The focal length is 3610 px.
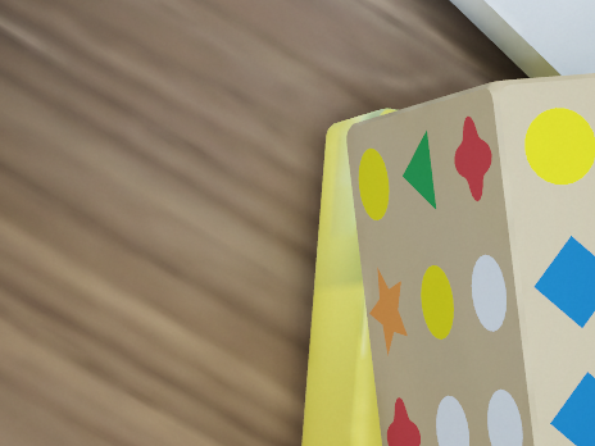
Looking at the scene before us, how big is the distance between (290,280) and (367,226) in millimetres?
30

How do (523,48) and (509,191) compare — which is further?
(523,48)

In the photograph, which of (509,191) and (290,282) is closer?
(509,191)

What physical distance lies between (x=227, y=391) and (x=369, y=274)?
0.04 m

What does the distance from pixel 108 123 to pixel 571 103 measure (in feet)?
0.31

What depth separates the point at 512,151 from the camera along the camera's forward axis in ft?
1.76

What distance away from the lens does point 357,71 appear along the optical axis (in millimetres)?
616

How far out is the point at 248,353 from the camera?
0.61 m

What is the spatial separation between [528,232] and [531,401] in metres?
0.03

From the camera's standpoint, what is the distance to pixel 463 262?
551mm

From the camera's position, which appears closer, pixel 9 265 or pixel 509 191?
pixel 509 191

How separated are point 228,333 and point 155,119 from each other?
3.8cm

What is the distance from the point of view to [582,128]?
54.0cm

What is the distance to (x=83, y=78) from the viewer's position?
1.969 ft

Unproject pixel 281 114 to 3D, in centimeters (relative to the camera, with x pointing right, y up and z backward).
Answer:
(-0.3, 1.8, -61.1)

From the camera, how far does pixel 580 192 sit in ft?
1.77

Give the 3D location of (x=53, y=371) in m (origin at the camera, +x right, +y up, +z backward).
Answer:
(-0.040, -0.024, -0.595)

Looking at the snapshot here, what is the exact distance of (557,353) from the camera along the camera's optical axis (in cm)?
53.7

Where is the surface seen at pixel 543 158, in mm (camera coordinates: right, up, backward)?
(37, 10, -538)

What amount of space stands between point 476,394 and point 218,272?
0.07 meters

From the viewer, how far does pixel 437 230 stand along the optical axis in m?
0.56
